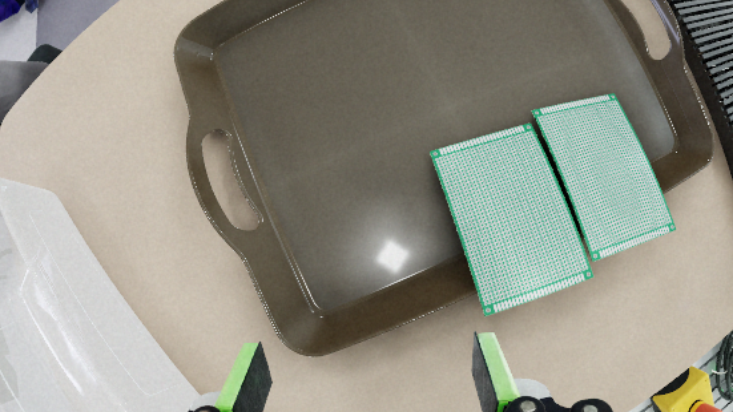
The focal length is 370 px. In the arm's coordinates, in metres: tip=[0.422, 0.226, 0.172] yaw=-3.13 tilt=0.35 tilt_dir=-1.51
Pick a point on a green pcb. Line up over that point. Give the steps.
Green pcb: pixel (484, 201)
Where the gripper would land: (381, 294)
Error right in the picture ≈ 0.075 m
Error up in the picture ≈ 0.061 m
Picture right, in the arm's axes = (cos(yaw), sin(yaw)) = (cos(-3.13), sin(-3.13)) = (-1.000, -0.012)
Picture up, in the arm's axes = (-sin(yaw), cos(yaw)) = (0.012, -1.000)
Move = error right × picture right + error up × picture up = 0.075 × (-1.000, -0.012) + 0.061 × (0.012, -1.000) = (-0.074, -0.062) m
New position = tip + move = (0.422, 0.226) + (-0.074, -0.062) = (0.348, 0.164) m
Distance to move = √((-0.074)² + (-0.062)²) = 0.097 m
Already lined up (within 0.02 m)? 0.097 ≥ 0.02, so no
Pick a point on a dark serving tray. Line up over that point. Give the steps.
Dark serving tray: pixel (319, 149)
Where the gripper would land: (381, 294)
Error right in the picture ≈ -0.039 m
Error up in the picture ≈ 0.107 m
Picture right, in the arm's axes = (cos(yaw), sin(yaw)) = (cos(-3.13), sin(-3.13)) = (-1.000, -0.012)
Picture up, in the arm's axes = (-sin(yaw), cos(yaw)) = (0.012, -1.000)
Move = error right × picture right + error up × picture up = -0.039 × (-1.000, -0.012) + 0.107 × (0.012, -1.000) = (0.040, -0.107) m
New position = tip + move = (0.422, 0.226) + (0.040, -0.107) = (0.462, 0.119) m
Distance to move = √(0.040² + (-0.107)²) = 0.114 m
Already lined up (within 0.02 m)? 0.114 ≥ 0.02, so no
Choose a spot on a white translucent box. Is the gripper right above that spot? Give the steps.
White translucent box: pixel (79, 370)
Where the gripper would land: (381, 294)
Error right in the picture ≈ -0.328 m
Error up in the picture ≈ -0.080 m
Picture right, in the arm's axes = (cos(yaw), sin(yaw)) = (cos(-3.13), sin(-3.13)) = (-1.000, -0.012)
Picture up, in the arm's axes = (-sin(yaw), cos(yaw)) = (0.012, -1.000)
Move = error right × picture right + error up × picture up = -0.328 × (-1.000, -0.012) + (-0.080) × (0.012, -1.000) = (0.327, 0.084) m
New position = tip + move = (0.422, 0.226) + (0.327, 0.084) = (0.749, 0.310) m
Distance to move = √(0.327² + 0.084²) = 0.338 m
Lined up (within 0.02 m)? 0.338 ≥ 0.02, so no
